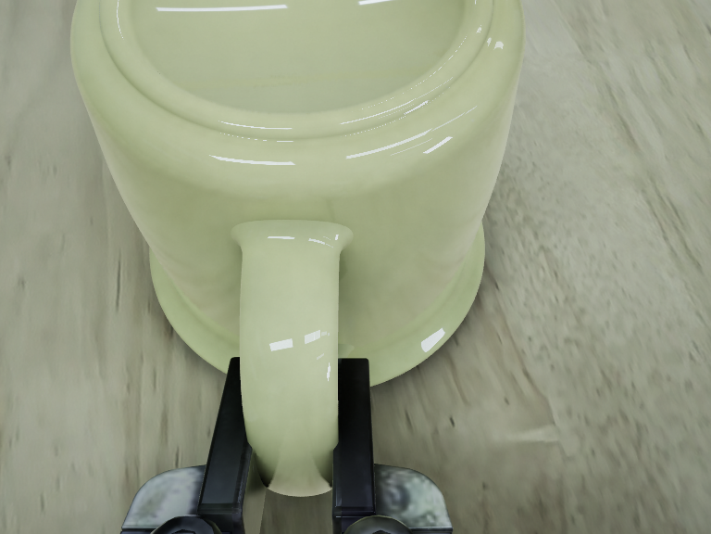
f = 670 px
The distance between the camera and the spot at pixel 569,294 comes out to 8 in.
The estimated distance from the spot at pixel 131,168 to the spot at pixel 453,487 is 4 in.
The spot at pixel 131,168 sits 5 in from the camera.
The distance from the camera to the spot at pixel 193,427 is 7 in.
Relative to the camera, the spot at pixel 25,180 sits at a depth of 8 in.
Straight-line distance, the spot at pixel 569,294 to the spot at pixel 43,171: 6 in.
Measured from the camera, the spot at pixel 37,164 is 8 in away.
Between the spot at pixel 453,487 and the spot at pixel 43,171, the one that lies farther from the camera is the spot at pixel 43,171.
